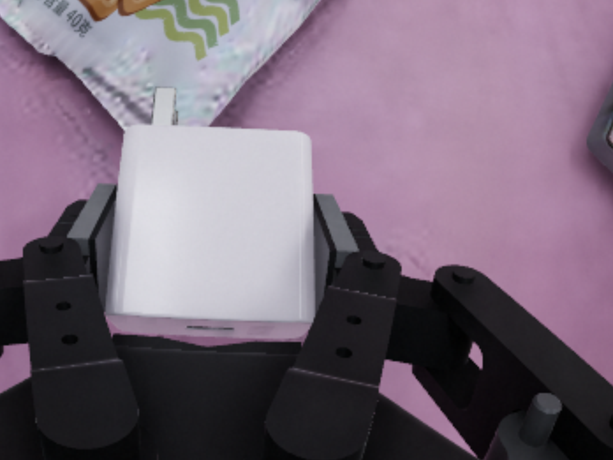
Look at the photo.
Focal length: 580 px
How far back from the lens is the white power adapter @ [206, 256] in m? -> Around 0.134 metres.
How far back from the lens is the point at [406, 78] in m? -> Around 0.253 metres.
How far back from the lens is the point at [228, 134] in m? -> Around 0.146 metres.
How far back from the lens is the point at [224, 291] in m? -> Around 0.132 metres.
How far back from the lens is the point at [162, 256] in m? -> Around 0.133 metres.
How far back from the lens is the point at [420, 295] in m? -> Around 0.119 metres.
